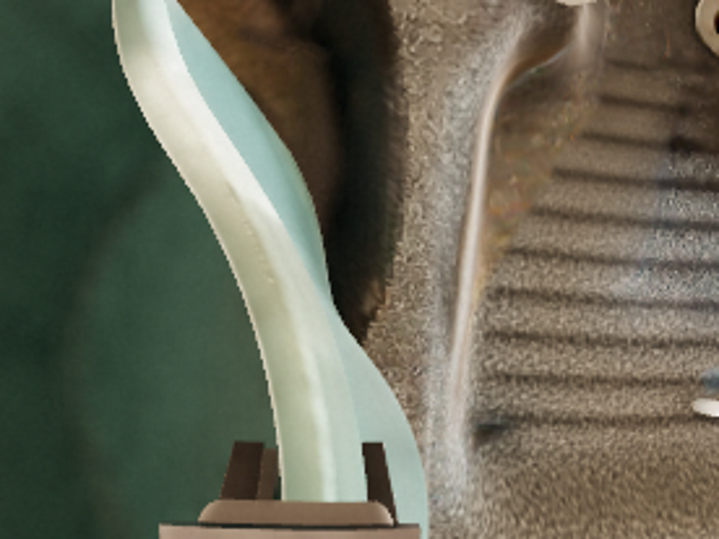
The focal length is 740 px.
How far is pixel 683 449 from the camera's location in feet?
1.53

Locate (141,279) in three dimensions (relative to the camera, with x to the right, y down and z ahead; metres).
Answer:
(-0.123, 0.007, 0.405)

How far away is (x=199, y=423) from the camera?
0.36 m

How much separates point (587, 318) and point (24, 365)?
0.34 m

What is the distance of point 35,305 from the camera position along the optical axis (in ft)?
1.31

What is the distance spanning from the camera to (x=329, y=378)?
0.14 meters

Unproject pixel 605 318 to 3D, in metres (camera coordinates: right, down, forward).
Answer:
(0.158, 0.034, 0.456)

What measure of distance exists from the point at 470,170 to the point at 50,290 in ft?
0.82

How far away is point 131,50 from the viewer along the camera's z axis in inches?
7.04

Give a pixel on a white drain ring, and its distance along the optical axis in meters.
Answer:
(715, 19), 0.457 meters

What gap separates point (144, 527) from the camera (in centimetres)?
35.6

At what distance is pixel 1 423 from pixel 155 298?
11.0 cm

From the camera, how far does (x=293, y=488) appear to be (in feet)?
0.43

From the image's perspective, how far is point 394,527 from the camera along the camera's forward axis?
0.07 metres
